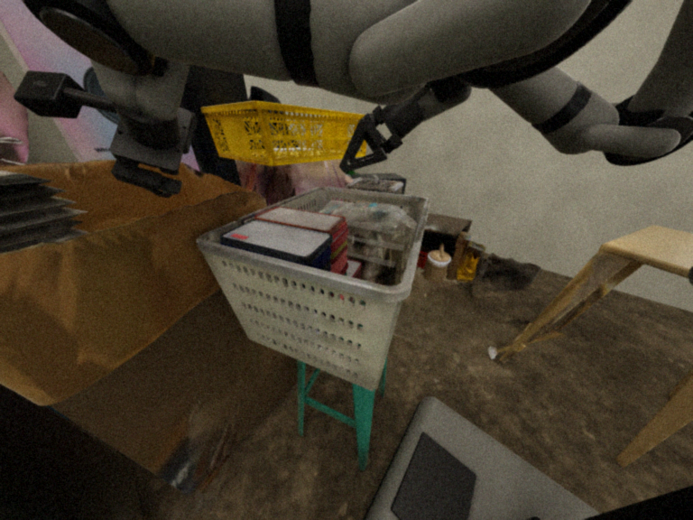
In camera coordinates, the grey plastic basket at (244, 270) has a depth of 30.5 cm.
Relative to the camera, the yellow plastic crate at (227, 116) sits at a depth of 53.2 cm.
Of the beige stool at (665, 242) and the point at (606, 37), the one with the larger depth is the point at (606, 37).
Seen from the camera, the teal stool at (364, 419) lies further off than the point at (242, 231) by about 22.8 cm.
